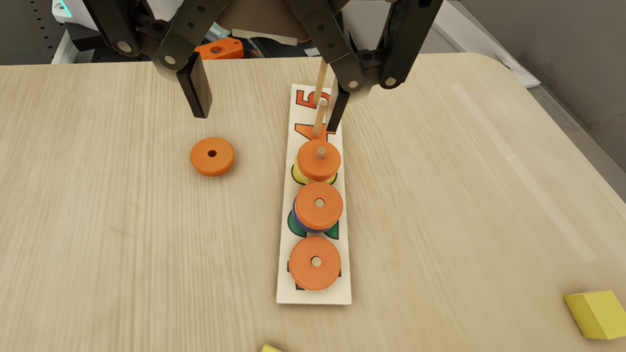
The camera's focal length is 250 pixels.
Prompt: Please estimate how far the blue disc at (310, 230) lies from the yellow block at (603, 313). In cm, please. No need to be exact. Digits only.
Response: 24

Prompt: From where this photo was taken, how far away is the blue disc at (310, 230) in cm? No need to be exact. Digits only.
Response: 19

Prompt: Looking at this photo, what's the depth of the surface at (114, 307) in cm? No need to be exact. Digits only.
Response: 17

Prompt: Guess how far the orange disc at (324, 275) is from the lens. In cm, please. No need to be exact. Digits only.
Response: 17

Prompt: Estimate how far from the lens the yellow block at (603, 313) is. In cm, please. No need to be exact. Digits only.
Response: 20

Prompt: is the surface at (309, 215) behind the surface at (287, 173) depth-wise
Response: No

Prompt: distance from camera to the surface at (556, 232) in cm? No need to be exact. Digits only.
Response: 25

